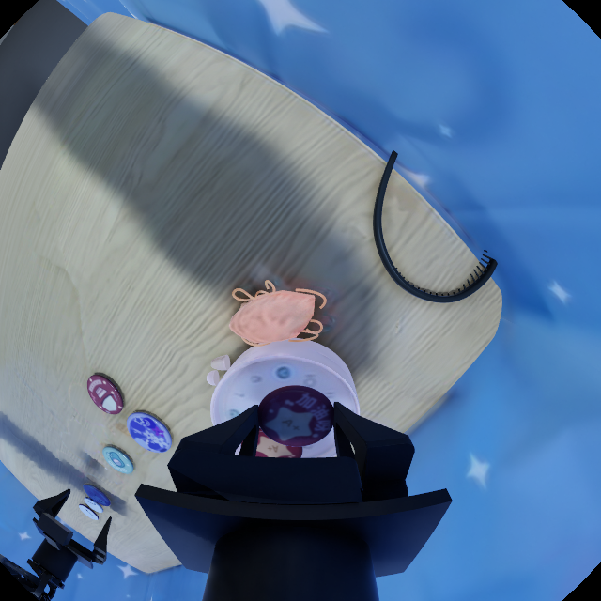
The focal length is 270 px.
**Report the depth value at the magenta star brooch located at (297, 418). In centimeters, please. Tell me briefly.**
Measured from the camera, the magenta star brooch located at (297, 418) is 16 centimeters away.

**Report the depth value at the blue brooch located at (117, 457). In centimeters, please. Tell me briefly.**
Measured from the camera, the blue brooch located at (117, 457) is 26 centimeters away.

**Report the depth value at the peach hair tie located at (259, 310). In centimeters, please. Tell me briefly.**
Measured from the camera, the peach hair tie located at (259, 310) is 19 centimeters away.

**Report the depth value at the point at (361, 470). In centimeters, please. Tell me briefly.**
Measured from the camera, the point at (361, 470) is 9 centimeters away.

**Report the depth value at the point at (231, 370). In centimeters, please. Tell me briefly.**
Measured from the camera, the point at (231, 370) is 19 centimeters away.

